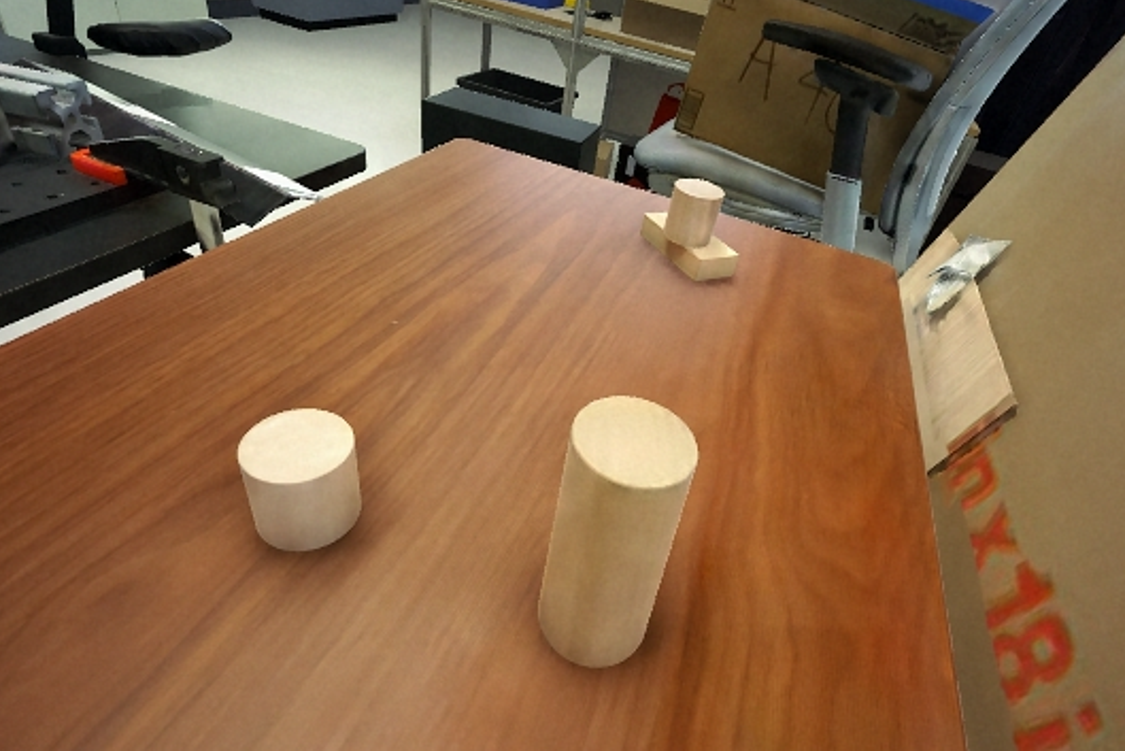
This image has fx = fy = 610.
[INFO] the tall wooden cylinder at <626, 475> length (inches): 2.8
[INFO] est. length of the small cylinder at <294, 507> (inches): 1.6
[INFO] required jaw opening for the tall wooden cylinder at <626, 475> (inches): 1.2
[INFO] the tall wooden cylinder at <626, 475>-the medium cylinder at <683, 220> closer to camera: tall wooden cylinder
